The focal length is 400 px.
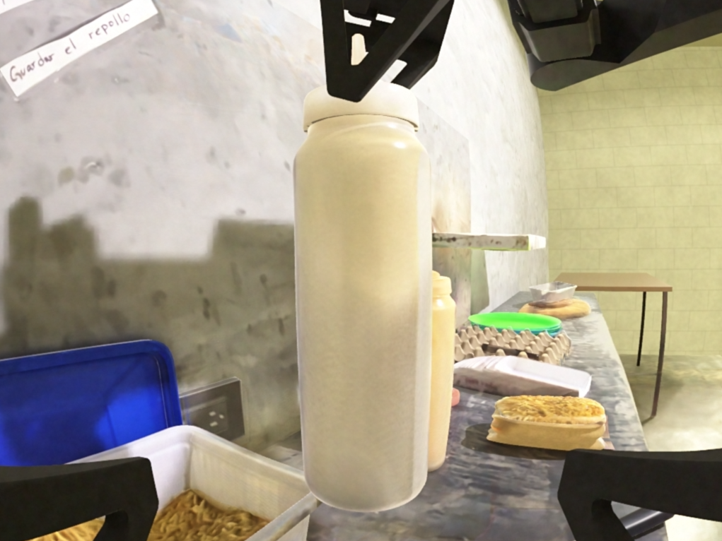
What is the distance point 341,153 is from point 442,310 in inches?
11.60

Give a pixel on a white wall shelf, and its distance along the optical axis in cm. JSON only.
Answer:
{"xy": [494, 244], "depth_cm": 79.1}

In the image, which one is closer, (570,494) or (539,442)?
(570,494)

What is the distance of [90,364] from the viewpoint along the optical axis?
284 millimetres

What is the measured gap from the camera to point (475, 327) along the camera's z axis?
1.062 meters

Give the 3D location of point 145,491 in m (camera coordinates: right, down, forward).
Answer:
(-0.046, 0.050, 0.069)

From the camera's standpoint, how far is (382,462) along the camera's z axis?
6.50 inches

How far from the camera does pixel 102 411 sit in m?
0.291

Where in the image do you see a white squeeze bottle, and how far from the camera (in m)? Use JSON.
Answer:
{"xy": [336, 186], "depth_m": 0.157}

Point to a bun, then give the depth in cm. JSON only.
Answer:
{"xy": [521, 414], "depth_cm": 46.5}

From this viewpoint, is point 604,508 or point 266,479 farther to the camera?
point 266,479

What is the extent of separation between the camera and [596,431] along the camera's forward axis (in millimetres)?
408

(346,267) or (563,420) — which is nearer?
(346,267)

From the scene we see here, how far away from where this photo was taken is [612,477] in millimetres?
61

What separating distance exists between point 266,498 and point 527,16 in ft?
1.561

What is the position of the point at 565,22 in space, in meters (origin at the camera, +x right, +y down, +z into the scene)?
(0.189, -0.219, 0.277)

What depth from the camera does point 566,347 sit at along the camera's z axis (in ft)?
2.822

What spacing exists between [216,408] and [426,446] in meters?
0.304

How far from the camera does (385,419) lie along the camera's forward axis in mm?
164

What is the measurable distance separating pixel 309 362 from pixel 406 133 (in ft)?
0.361
